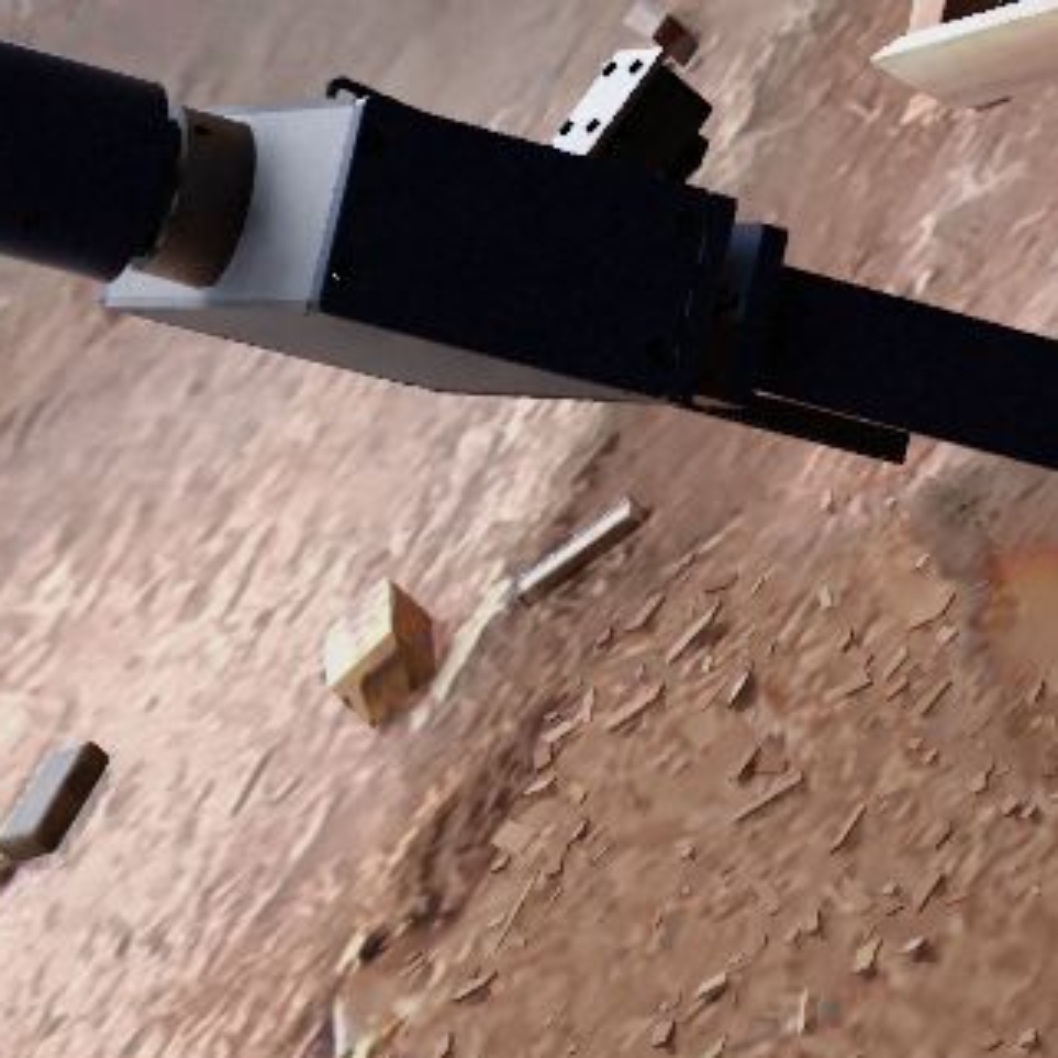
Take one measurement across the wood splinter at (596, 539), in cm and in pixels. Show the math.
Actual size ≈ 4.8 cm
Edges: (517, 599), (640, 507)
Size in the image = √((640 − 517)² + (599 − 507)²) = 154 px
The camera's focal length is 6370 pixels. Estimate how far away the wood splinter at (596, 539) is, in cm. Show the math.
Distance = focal length × actual size / size in the image = 6370 × 4.8 / 154 = 198.5 cm
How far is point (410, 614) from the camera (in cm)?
195.0
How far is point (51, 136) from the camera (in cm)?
129.6
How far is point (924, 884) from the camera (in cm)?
161.3
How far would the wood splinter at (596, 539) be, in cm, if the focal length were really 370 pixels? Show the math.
Distance = focal length × actual size / size in the image = 370 × 4.8 / 154 = 11.5 cm
